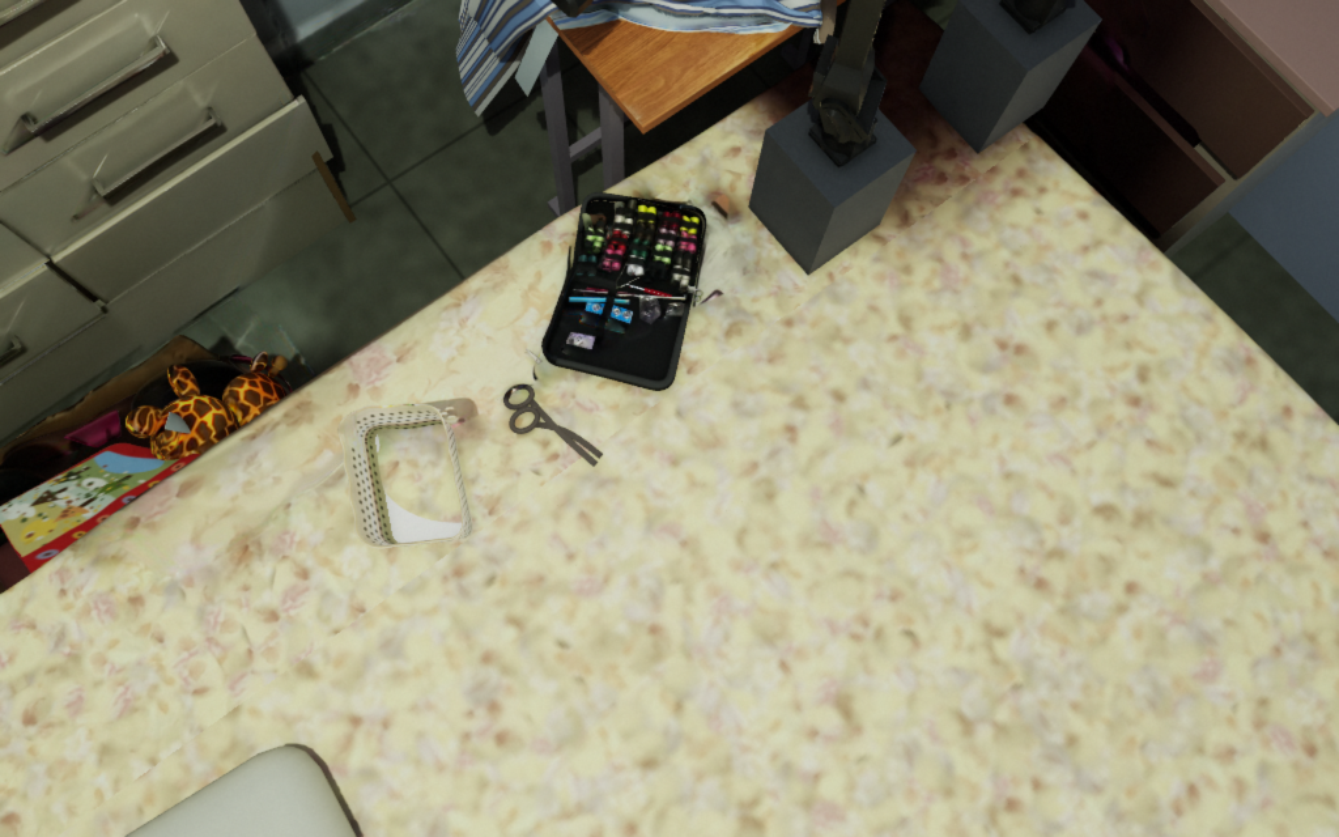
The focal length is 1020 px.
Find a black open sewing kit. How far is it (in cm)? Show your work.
Pixel: (621, 351)
Edge pixels: (570, 270), (690, 305)
Span in the image = sqrt((690 - 570)**2 + (305 - 270)**2) = 125 px
Physical span ~ 17.5 cm
Depth = focal length * physical span / span in the image = 1020 * 17.5 / 125 = 142.8 cm
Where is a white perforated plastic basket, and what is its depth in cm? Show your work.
Pixel: (400, 530)
Edge pixels: (392, 404), (417, 545)
Span in the image = sqrt((417 - 392)**2 + (545 - 404)**2) = 143 px
Physical span ~ 18.5 cm
Depth = focal length * physical span / span in the image = 1020 * 18.5 / 143 = 132.0 cm
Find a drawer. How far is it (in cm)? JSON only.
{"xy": [37, 321], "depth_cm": 174.5}
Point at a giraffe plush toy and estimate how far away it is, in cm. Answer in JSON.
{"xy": [168, 434], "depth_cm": 156.5}
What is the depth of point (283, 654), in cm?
128.1
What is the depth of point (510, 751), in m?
1.26
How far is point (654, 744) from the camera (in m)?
1.26
